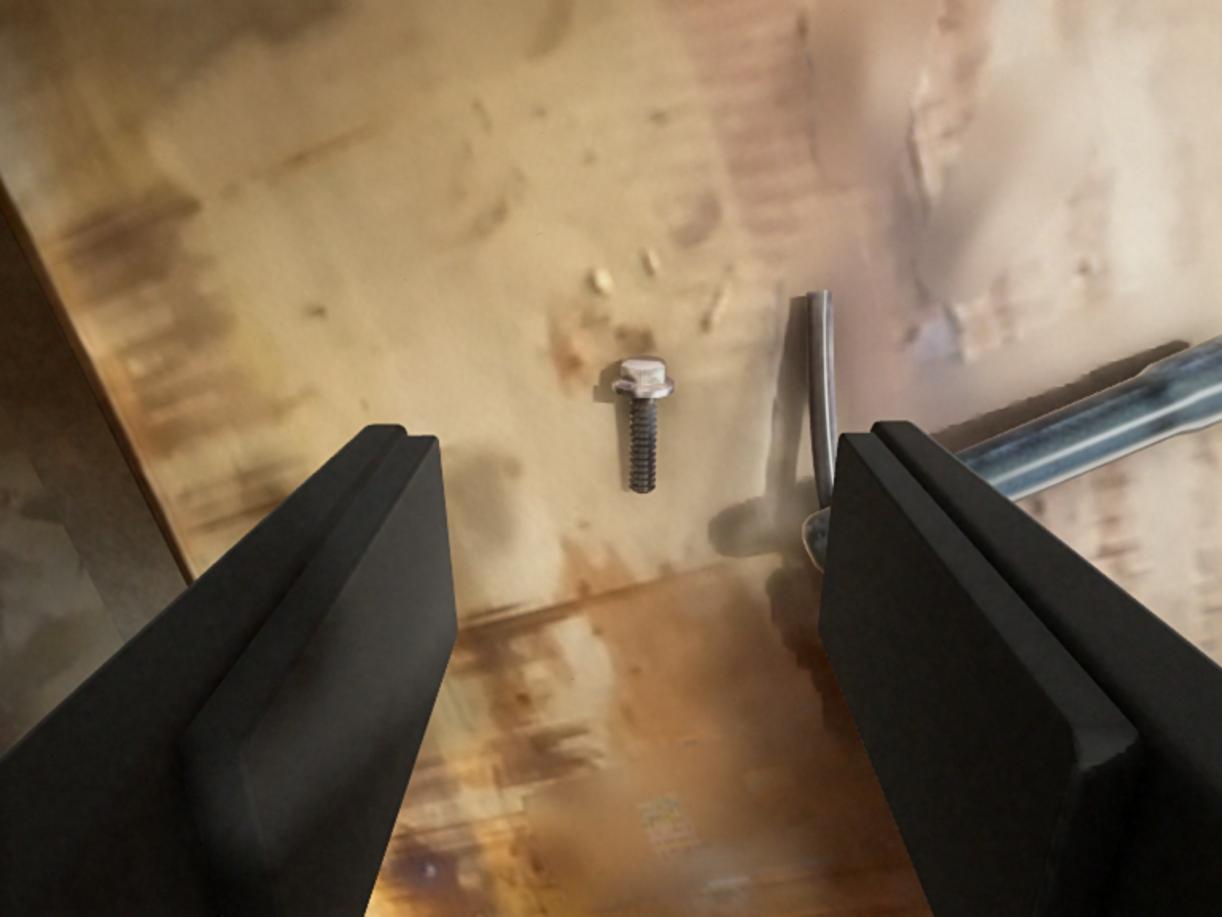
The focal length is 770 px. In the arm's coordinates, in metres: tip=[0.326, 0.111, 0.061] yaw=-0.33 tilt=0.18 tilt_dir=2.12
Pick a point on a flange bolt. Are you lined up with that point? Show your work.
Flange bolt: at (632, 381)
Where the gripper would land: (686, 385)
Gap right in the image ≈ -0.010 m
Gap up in the image ≈ 0.002 m
Image right, in the arm's axes = (cos(yaw), sin(yaw)) = (cos(-0.33), sin(-0.33)) = (0.946, -0.324)
Image up, in the arm's axes = (-sin(yaw), cos(yaw)) = (0.324, 0.946)
Move = gap right · image right + gap up · image up = -0.010 · (0.946, -0.324) + 0.002 · (0.324, 0.946) = (-0.009, 0.005) m
Goal = tip + move = (0.326, 0.111) + (-0.009, 0.005) = (0.317, 0.116) m
Length of the move = √((-0.009)² + 0.005²) = 0.010 m
Lined up (within 0.02 m)? 0.010 < 0.02, so yes
